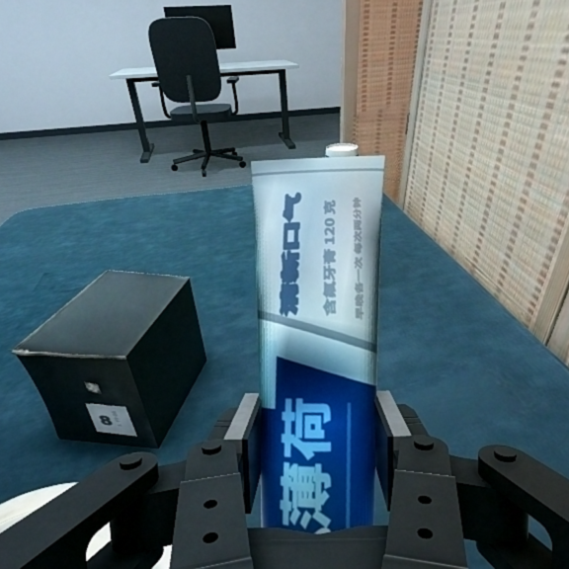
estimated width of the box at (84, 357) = 151mm
